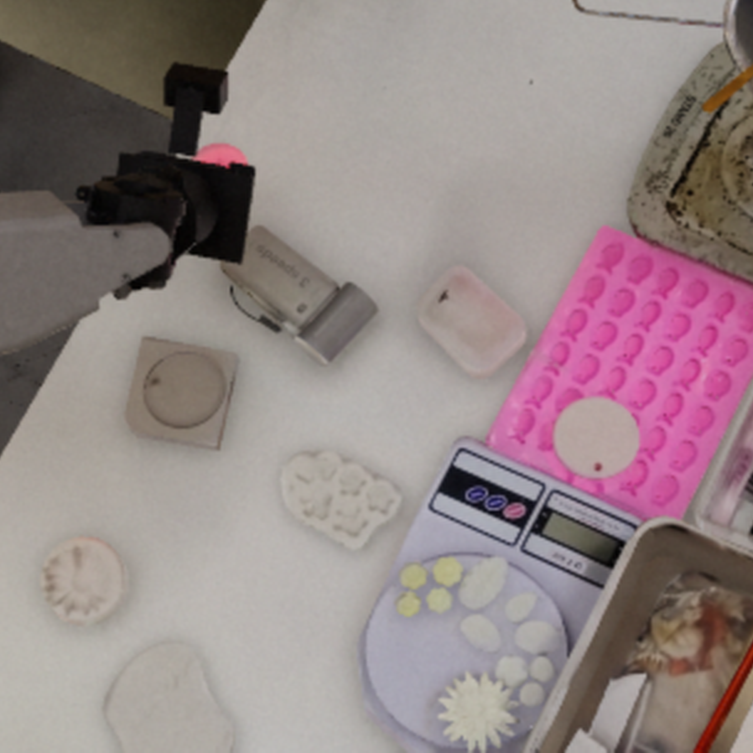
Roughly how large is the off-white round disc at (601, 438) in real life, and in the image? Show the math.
Real size: about 6.2 cm
Edges: (552, 438), (638, 438)
Apparent size = 638 - 552 = 86 px
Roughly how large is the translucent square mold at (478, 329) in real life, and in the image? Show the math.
Real size: about 8.2 cm
Edges: (433, 283), (508, 359)
Apparent size = sqrt((508 - 433)^2 + (359 - 283)^2) = 107 px
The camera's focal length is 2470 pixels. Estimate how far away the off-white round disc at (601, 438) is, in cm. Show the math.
Depth = focal length * real size / apparent size = 2470 * 6.2 / 86 = 178.1 cm
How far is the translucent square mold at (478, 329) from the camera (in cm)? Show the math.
Depth = focal length * real size / apparent size = 2470 * 8.2 / 107 = 189.3 cm
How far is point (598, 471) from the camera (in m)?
1.827
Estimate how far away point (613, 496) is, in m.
1.821
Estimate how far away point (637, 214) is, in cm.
189.8
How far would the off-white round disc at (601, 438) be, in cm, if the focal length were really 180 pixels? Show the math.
Depth = focal length * real size / apparent size = 180 * 6.2 / 86 = 13.0 cm
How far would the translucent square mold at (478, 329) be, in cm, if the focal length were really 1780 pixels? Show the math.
Depth = focal length * real size / apparent size = 1780 * 8.2 / 107 = 136.4 cm
